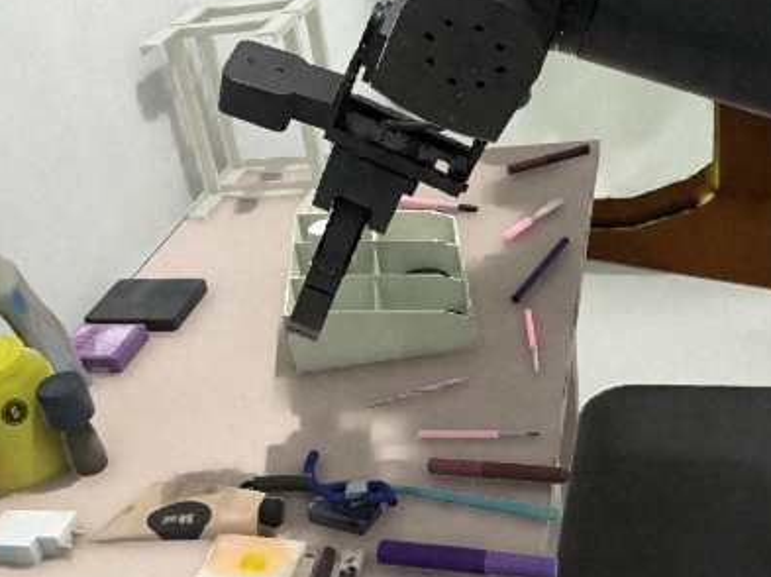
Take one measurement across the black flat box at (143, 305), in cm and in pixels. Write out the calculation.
Real size ≈ 11.4 cm
Opposite edges: (96, 305), (196, 305)
Apparent size = 196 - 96 = 100 px
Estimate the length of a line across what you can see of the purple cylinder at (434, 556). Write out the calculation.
Real size ≈ 7.5 cm
Opposite edges: (376, 551), (484, 562)
Apparent size = √((484 - 376)² + (562 - 551)²) = 109 px
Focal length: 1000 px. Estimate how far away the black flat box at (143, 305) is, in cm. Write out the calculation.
Distance = focal length · real size / apparent size = 1000 · 11.4 / 100 = 114.0 cm
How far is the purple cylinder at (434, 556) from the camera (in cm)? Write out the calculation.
Distance = focal length · real size / apparent size = 1000 · 7.5 / 109 = 68.8 cm
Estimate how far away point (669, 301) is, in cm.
202.6
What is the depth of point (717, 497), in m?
1.088
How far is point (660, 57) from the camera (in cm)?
50.0
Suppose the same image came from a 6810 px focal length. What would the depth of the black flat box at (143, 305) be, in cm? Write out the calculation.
Distance = focal length · real size / apparent size = 6810 · 11.4 / 100 = 776.3 cm
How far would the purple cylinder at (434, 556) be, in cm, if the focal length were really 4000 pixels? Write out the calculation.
Distance = focal length · real size / apparent size = 4000 · 7.5 / 109 = 275.2 cm
